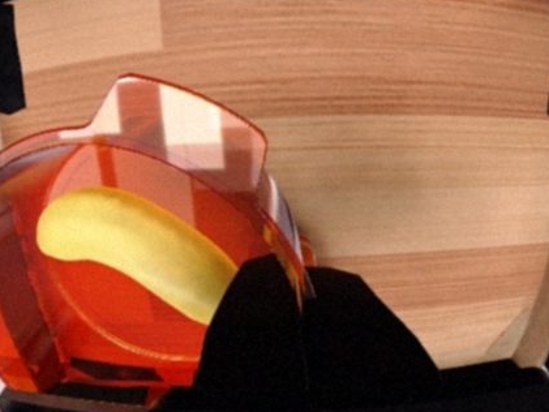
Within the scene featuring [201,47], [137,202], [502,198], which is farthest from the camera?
[502,198]

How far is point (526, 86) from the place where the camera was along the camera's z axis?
0.472ft

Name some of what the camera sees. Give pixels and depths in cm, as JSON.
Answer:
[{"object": "yellow toy banana", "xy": [198, 264], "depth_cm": 9.3}]

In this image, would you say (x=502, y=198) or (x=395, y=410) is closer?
(x=395, y=410)

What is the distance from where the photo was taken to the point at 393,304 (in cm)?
18.0

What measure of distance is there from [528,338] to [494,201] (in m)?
0.085

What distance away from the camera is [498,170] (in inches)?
6.18

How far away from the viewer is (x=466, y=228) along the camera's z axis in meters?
0.166

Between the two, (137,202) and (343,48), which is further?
(343,48)

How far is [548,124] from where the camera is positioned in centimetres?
14.9

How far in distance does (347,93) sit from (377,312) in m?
0.100

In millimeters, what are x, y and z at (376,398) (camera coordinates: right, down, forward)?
(6, 11, 21)

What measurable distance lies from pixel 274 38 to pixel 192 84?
34mm

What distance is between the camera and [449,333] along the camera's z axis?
0.187 metres

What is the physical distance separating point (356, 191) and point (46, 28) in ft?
0.454

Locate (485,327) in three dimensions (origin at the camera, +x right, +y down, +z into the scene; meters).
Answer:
(0.109, 0.062, 0.187)

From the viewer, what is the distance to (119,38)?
137 mm

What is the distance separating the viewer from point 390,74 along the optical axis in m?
0.143
